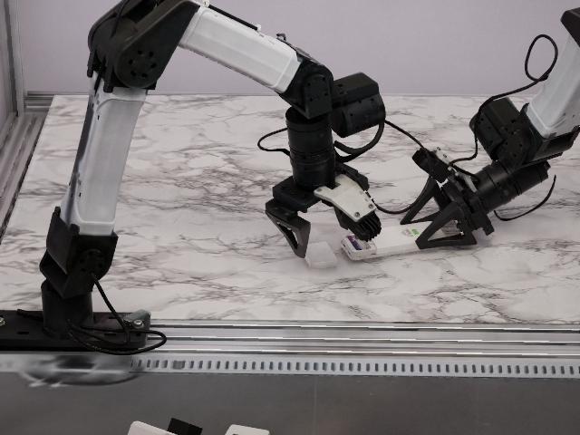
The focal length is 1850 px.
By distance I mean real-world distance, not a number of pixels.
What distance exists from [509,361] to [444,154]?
341 mm

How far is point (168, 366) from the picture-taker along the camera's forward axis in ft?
7.478

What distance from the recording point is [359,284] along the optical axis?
8.059 feet

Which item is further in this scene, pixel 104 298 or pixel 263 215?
pixel 263 215

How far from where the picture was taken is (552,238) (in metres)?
2.562

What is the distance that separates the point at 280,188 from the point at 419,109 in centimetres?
58.0

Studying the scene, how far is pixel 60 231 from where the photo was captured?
7.457ft

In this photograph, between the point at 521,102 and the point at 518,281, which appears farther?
the point at 521,102

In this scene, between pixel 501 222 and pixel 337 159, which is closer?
pixel 337 159

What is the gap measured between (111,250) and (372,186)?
55.4cm

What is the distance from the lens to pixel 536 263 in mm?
2502

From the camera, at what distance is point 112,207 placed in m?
2.264

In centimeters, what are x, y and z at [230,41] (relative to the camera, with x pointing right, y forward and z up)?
(-7.2, 224.5, 21.3)

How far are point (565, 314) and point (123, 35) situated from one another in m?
0.677

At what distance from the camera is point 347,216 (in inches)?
93.83

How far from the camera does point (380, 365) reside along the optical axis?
227.6 centimetres

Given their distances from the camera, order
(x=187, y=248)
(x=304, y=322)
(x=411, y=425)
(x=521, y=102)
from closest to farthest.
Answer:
(x=411, y=425), (x=304, y=322), (x=187, y=248), (x=521, y=102)

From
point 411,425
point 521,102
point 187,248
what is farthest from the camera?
point 521,102

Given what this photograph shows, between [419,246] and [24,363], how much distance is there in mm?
572

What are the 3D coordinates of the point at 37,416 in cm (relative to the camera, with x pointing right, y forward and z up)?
(-29.8, 218.9, -23.5)

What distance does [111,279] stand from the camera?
2.474 meters

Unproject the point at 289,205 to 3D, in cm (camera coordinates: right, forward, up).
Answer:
(-0.1, 241.2, 1.6)

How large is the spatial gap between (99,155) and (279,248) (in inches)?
15.80
